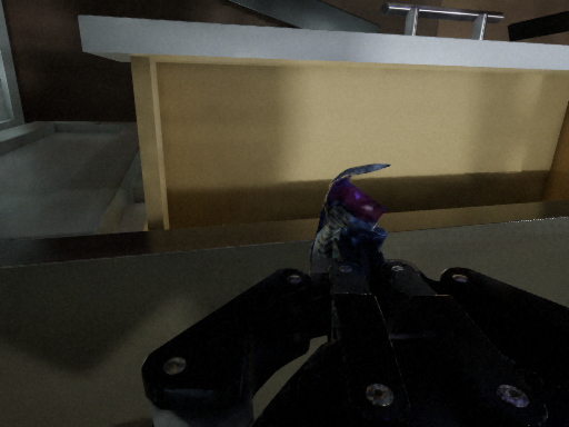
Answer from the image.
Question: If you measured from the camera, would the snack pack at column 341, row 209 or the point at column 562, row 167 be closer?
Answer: the snack pack at column 341, row 209

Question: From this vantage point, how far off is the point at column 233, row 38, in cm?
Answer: about 23.0 cm

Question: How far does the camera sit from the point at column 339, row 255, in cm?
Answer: about 14.1 cm

